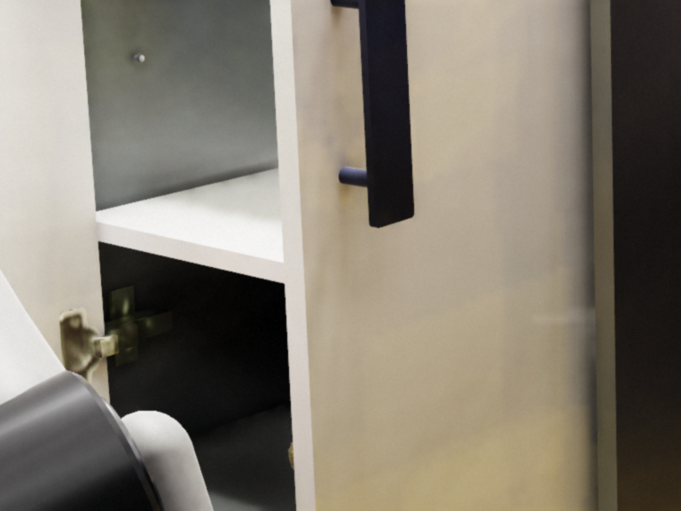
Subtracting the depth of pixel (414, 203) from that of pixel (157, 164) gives 2 ft.
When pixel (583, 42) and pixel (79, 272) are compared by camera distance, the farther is pixel (79, 272).
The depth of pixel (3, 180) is 6 ft.
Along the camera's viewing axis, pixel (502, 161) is 5 ft out.
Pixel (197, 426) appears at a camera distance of 7 ft.
